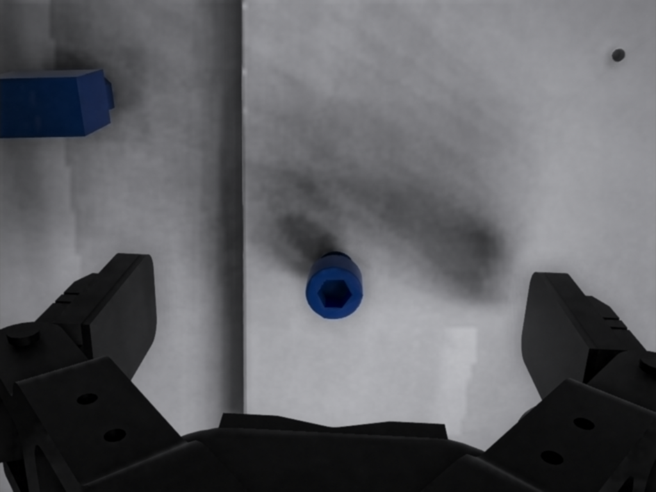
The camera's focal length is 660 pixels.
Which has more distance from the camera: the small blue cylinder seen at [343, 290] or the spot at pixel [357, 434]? Comparing how far the spot at pixel [357, 434] and the small blue cylinder seen at [343, 290] are from the camera, the farther is the small blue cylinder seen at [343, 290].
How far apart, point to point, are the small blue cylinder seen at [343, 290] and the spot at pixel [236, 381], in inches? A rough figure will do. Between the small blue cylinder seen at [343, 290] and the spot at pixel [236, 381], the distance is 2 inches.
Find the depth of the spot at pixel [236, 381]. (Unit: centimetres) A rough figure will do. The spot at pixel [236, 381] sits 19 centimetres from the camera.
